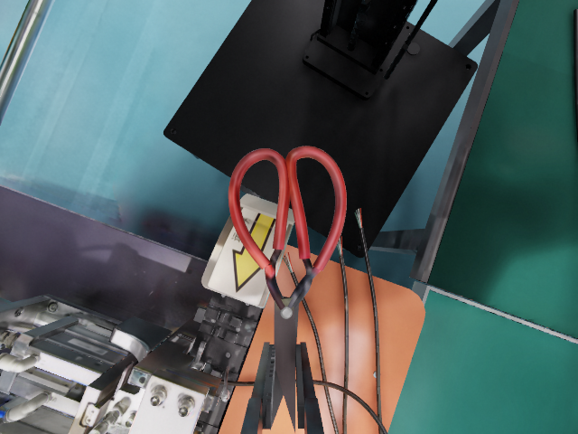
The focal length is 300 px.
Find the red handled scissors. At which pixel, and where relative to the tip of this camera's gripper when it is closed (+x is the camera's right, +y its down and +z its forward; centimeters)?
(282, 304), offset (-0.2, -3.1, -0.4)

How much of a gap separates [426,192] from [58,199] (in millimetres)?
1172

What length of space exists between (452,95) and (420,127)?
0.102 metres

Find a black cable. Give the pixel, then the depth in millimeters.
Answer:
(378, 366), 282 millimeters

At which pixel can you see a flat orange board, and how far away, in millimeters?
[407, 306], 291 millimeters

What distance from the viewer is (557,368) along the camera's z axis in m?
0.306

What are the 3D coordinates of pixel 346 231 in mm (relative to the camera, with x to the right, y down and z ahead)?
(120, 31, 628)

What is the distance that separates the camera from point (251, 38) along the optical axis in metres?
0.655

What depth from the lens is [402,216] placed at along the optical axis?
962mm

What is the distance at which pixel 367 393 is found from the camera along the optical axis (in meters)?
0.285

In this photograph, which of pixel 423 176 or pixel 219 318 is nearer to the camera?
pixel 219 318

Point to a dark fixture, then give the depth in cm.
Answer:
(238,330), 28.4 cm

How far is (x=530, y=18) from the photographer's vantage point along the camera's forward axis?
1.106 ft

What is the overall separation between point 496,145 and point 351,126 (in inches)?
13.81

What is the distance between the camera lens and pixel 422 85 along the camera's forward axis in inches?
25.70

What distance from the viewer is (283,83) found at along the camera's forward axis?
25.55 inches

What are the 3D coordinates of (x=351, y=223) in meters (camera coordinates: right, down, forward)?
(0.131, 0.014, 0.629)

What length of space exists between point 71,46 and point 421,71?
108.1 centimetres

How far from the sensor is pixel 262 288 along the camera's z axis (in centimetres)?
27.3

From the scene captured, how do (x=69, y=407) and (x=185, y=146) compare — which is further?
(x=185, y=146)

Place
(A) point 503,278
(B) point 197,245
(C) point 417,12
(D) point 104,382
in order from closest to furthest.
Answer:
(D) point 104,382 < (A) point 503,278 < (B) point 197,245 < (C) point 417,12
